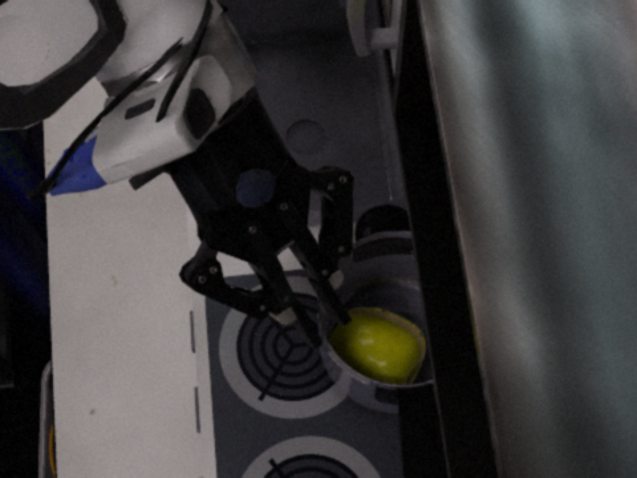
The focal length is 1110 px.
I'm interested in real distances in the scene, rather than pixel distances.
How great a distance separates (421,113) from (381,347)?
0.187 metres

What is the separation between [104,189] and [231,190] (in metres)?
0.876

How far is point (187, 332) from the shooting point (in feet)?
4.709

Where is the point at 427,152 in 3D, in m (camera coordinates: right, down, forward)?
(0.070, -0.056, 0.711)

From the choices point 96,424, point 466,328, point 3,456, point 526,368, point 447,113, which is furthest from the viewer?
point 3,456

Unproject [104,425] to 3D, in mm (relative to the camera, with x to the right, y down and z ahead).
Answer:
(-270, 235, 1386)

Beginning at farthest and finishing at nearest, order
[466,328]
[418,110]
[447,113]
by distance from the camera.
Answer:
[418,110]
[466,328]
[447,113]

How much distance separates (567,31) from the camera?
555 mm

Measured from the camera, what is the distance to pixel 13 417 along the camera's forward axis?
2.290 m

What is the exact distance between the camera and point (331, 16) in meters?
1.059

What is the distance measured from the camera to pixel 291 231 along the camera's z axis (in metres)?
0.722

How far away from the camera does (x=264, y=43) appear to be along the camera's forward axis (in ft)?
3.541

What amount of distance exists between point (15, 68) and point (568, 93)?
287 mm

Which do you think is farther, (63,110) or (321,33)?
(63,110)

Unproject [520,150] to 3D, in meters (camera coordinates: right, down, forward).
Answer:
(0.096, -0.042, 0.527)

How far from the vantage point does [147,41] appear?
0.635 metres

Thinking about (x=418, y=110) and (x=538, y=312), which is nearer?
(x=538, y=312)

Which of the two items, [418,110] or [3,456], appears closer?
[418,110]

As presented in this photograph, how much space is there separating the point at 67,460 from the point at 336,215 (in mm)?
764

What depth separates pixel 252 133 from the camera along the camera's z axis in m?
0.678

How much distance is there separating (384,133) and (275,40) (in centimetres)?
14.7

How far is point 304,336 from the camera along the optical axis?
76.0 cm

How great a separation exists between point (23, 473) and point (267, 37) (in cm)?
145.5
